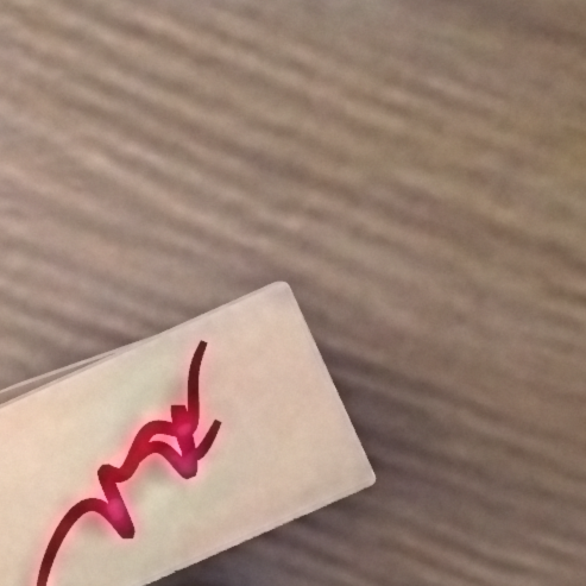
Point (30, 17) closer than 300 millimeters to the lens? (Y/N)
Y

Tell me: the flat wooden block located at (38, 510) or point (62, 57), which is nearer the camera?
the flat wooden block located at (38, 510)

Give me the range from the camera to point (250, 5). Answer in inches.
around 8.9 inches

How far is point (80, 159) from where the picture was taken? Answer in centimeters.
around 22.6 centimeters

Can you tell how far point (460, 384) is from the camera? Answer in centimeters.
around 22.9 centimeters

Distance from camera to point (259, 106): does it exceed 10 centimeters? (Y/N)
Y

